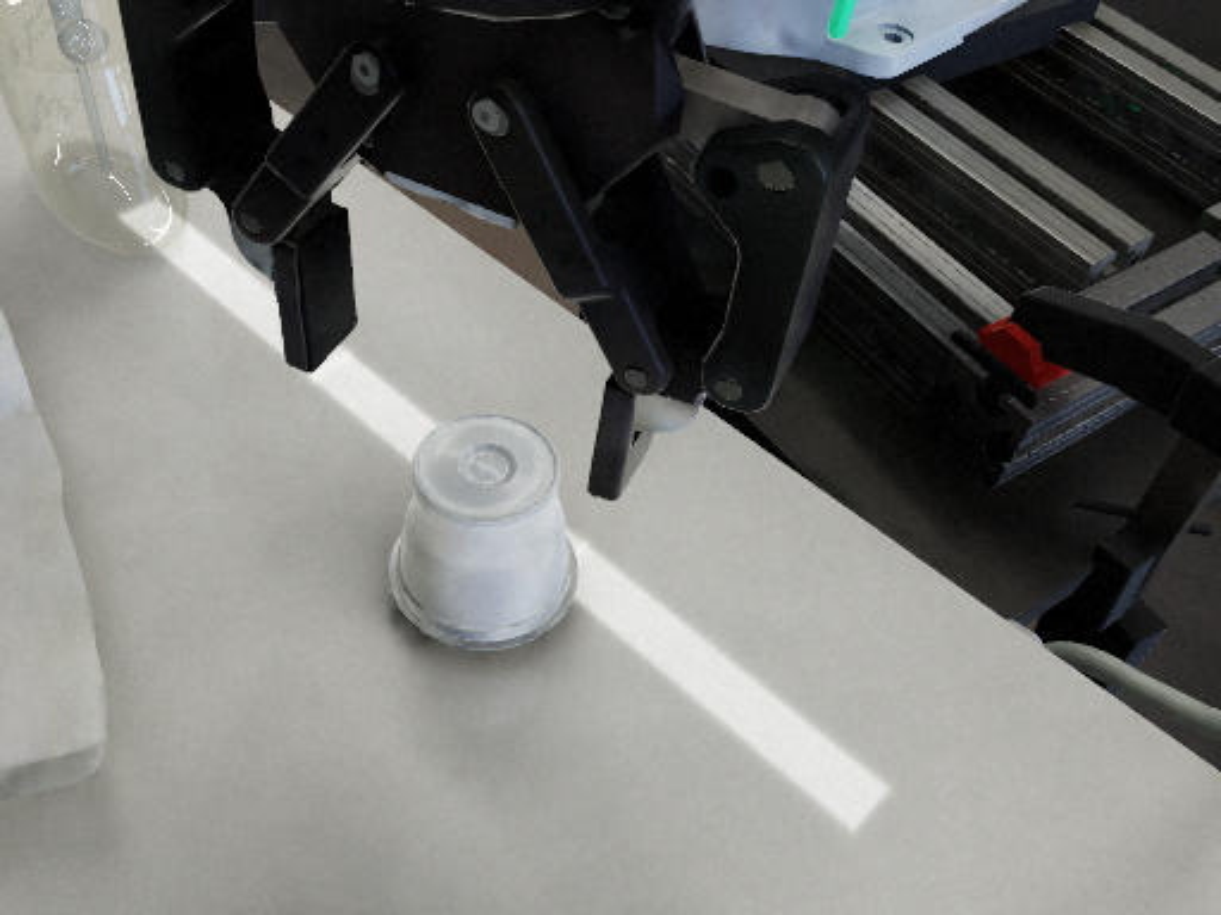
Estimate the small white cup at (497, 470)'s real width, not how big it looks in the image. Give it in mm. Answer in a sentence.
A grasp on the small white cup at (497, 470) requires a jaw opening of about 41 mm.
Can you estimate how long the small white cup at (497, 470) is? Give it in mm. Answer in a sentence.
A ruler laid along the small white cup at (497, 470) would read about 62 mm.
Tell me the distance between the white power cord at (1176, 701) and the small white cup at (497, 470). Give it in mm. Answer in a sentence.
The small white cup at (497, 470) lies at a distance from the white power cord at (1176, 701) of about 202 mm.
